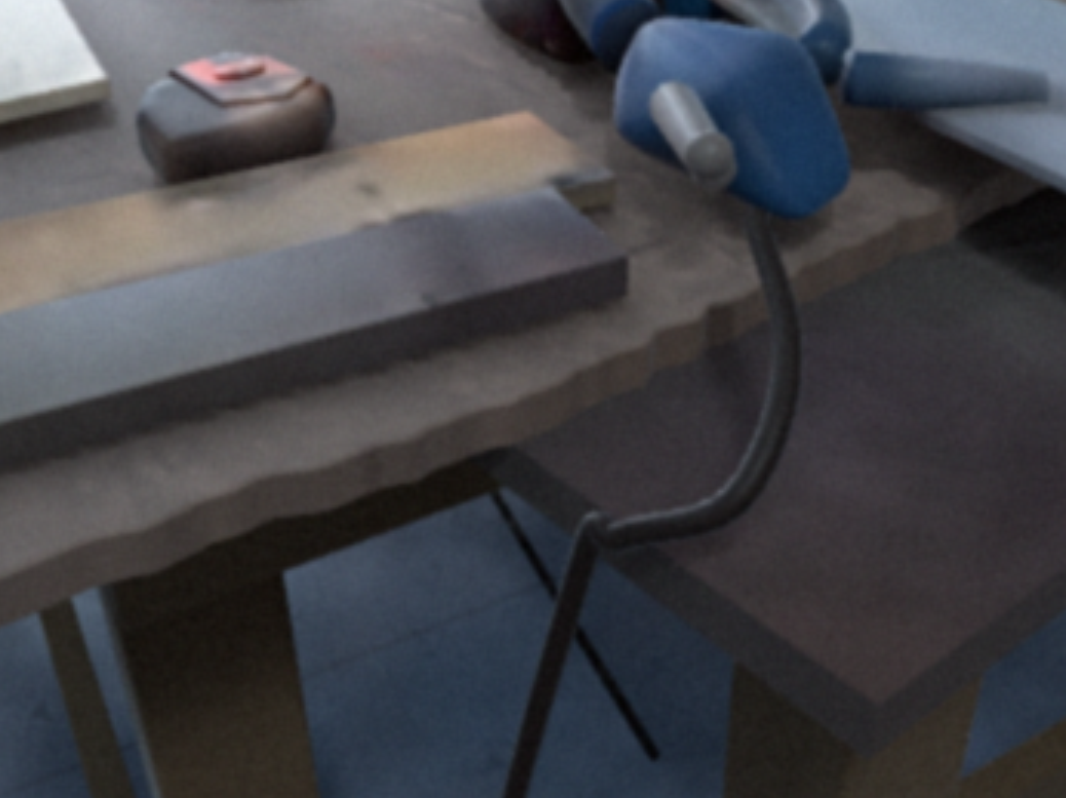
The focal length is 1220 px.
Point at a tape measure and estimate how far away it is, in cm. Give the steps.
Pixel: (207, 140)
Opposite edges: (136, 132), (329, 92)
Apparent size = √((329 − 136)² + (132 − 92)²) = 197 px
Physical size ≈ 8.5 cm
Depth = focal length × physical size ÷ apparent size = 1220 × 8.5 ÷ 197 = 52.6 cm
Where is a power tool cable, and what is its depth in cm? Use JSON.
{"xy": [781, 423], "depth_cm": 32.5}
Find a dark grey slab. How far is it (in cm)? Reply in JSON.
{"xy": [192, 349], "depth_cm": 37.8}
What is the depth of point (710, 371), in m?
0.422
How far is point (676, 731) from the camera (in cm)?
128.6
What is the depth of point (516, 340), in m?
0.412
